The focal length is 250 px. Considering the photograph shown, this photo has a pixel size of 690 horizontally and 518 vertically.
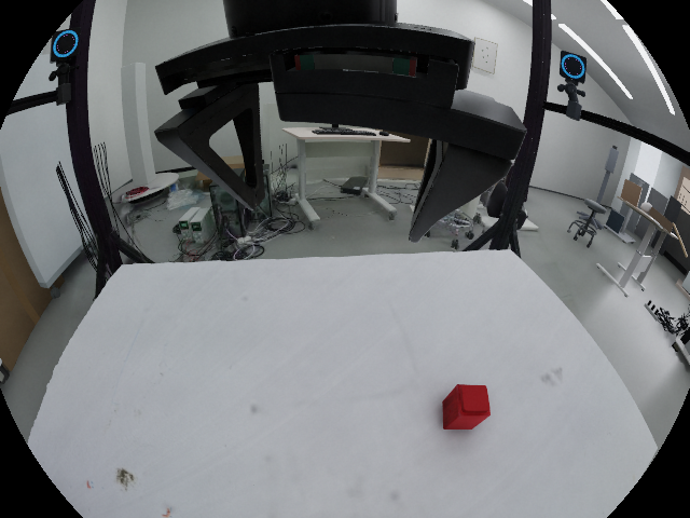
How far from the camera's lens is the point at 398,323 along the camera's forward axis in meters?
0.30

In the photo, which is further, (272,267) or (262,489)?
(272,267)

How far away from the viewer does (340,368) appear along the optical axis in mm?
242

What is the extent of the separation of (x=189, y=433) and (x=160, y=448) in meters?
0.04

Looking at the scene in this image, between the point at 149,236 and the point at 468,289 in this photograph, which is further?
the point at 149,236

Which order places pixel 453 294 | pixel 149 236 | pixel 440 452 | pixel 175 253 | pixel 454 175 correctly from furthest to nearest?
pixel 149 236 > pixel 175 253 > pixel 453 294 > pixel 440 452 > pixel 454 175

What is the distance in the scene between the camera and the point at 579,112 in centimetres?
62.9

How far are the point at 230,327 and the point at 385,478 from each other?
0.23 m

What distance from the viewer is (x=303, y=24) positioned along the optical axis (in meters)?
0.04

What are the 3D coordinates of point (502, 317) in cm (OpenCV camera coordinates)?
(22.7, 8.4, 30.9)

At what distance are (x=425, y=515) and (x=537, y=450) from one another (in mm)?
134

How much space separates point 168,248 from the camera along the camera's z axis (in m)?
1.39

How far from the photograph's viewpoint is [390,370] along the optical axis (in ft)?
0.80

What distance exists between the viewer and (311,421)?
192 mm

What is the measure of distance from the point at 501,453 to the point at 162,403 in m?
0.33

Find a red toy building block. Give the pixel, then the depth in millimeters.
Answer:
(461,411), 168 millimeters

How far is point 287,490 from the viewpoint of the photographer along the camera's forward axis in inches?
5.36

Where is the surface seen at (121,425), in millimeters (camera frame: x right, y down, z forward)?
(-220, 164, 140)
